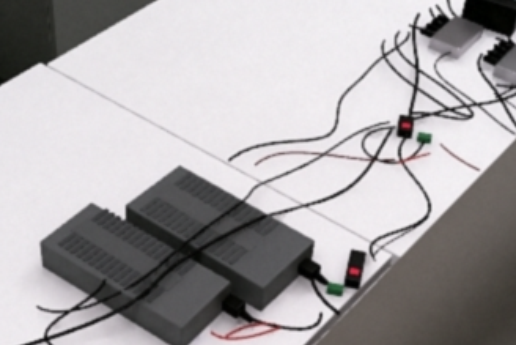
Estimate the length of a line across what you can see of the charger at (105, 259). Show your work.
Real size ≈ 11.4 cm
Endpoints: (85, 292), (129, 222)
Size in pixels = √((129 - 85)² + (292 - 222)²) = 83 px
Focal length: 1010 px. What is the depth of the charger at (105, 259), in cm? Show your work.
Distance = focal length × real size / size in pixels = 1010 × 11.4 / 83 = 138.7 cm
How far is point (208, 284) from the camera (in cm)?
129.5
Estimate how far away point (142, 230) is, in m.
1.356
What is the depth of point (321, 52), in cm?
177.5
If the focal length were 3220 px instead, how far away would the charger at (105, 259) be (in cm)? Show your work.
Distance = focal length × real size / size in pixels = 3220 × 11.4 / 83 = 442.3 cm
